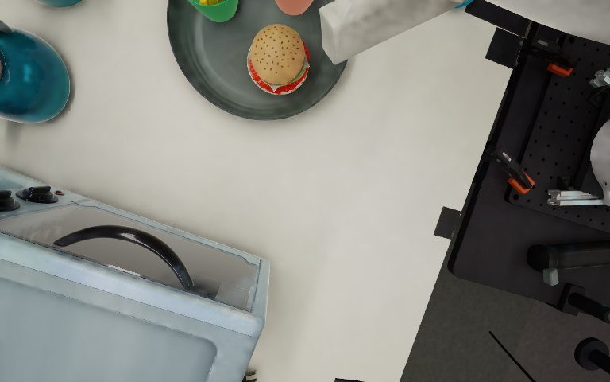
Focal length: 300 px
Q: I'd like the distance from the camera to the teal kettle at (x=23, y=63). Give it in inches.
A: Approximately 14.3in.
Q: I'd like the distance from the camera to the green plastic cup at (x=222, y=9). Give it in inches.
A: Approximately 14.5in.
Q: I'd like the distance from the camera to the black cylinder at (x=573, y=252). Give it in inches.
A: Approximately 20.9in.
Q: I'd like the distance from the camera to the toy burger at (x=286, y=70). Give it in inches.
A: Approximately 14.1in.
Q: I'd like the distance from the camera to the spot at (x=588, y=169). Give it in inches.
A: Approximately 19.9in.
